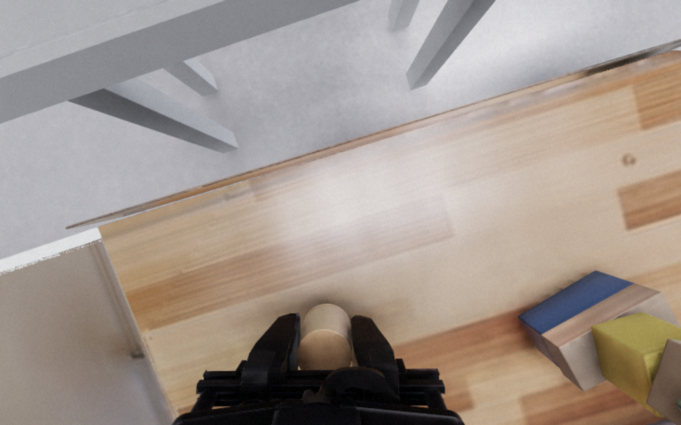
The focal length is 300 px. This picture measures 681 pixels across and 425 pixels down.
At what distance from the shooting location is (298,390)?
12.0 cm

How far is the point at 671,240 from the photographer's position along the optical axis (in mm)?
195

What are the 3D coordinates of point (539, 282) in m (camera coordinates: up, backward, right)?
(-0.047, -0.198, 0.132)

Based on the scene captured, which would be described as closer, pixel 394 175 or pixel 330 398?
pixel 330 398

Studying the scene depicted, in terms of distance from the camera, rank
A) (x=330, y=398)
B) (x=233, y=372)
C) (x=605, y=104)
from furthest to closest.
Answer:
(x=605, y=104) → (x=233, y=372) → (x=330, y=398)

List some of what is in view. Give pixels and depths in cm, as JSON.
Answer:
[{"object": "rectangular block", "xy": [572, 361], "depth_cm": 15.6}, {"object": "yellow block", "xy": [626, 347], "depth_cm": 13.4}]

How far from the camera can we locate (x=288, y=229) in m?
0.196

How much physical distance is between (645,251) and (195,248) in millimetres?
296

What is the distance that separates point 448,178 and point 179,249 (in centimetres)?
18.2

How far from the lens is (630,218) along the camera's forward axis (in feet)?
0.636

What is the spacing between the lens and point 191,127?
0.484m

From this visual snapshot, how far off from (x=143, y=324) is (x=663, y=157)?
1.171ft

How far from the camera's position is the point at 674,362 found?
11.9 cm

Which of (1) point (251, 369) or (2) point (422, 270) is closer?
(1) point (251, 369)

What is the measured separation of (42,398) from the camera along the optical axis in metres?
0.207

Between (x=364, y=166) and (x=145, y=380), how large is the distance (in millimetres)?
209

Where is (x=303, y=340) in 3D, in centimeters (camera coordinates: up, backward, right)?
(-6.3, -14.7, -1.8)

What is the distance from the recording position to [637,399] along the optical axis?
0.449 ft
